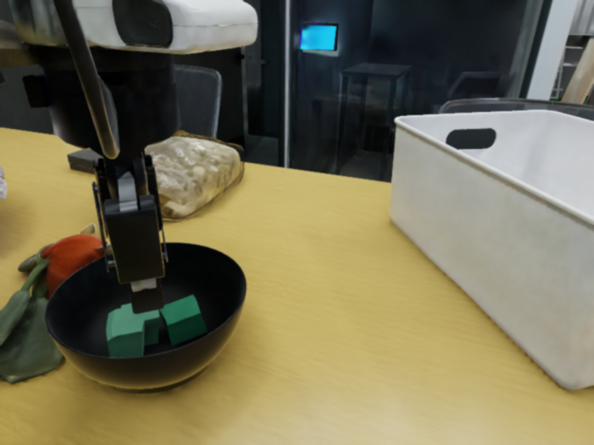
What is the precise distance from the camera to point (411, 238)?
0.592 m

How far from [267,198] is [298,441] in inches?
18.35

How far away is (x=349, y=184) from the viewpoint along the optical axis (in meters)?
0.797

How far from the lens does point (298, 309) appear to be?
1.503 feet

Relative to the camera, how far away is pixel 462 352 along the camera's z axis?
404mm

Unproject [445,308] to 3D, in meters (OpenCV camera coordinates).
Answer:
(0.168, 0.097, 0.465)

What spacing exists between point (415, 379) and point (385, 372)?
27mm

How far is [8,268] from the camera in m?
0.517

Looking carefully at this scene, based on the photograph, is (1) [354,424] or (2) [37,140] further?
(2) [37,140]

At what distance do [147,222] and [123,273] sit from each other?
0.135 ft

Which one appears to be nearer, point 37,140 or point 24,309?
point 24,309

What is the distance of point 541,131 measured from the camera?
0.669m

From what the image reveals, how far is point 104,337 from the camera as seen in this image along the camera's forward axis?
0.400 meters

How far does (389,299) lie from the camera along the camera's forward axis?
1.567 feet

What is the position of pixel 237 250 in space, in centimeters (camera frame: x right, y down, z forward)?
(-8.2, 3.9, 56.7)

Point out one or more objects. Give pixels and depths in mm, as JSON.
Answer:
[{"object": "green block", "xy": [179, 312], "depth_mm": 400}]

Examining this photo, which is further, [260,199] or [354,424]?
[260,199]

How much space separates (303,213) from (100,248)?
323 millimetres
